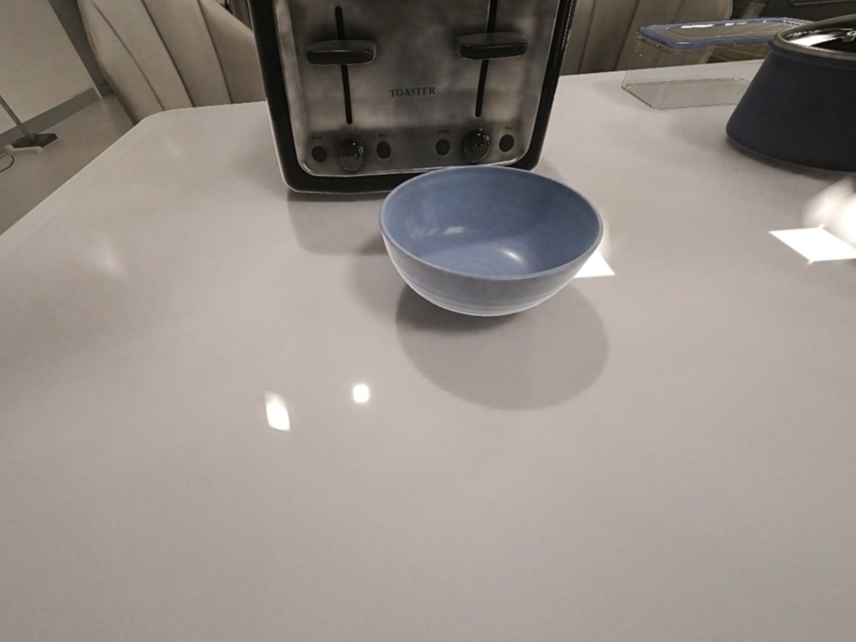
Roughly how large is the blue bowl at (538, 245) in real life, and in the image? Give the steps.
Physical size: about 12.2 cm
Edges: (384, 240), (600, 240)
Apparent size = 600 - 384 = 216 px
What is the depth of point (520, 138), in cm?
31.6
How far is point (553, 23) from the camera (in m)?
0.26
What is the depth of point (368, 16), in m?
0.25
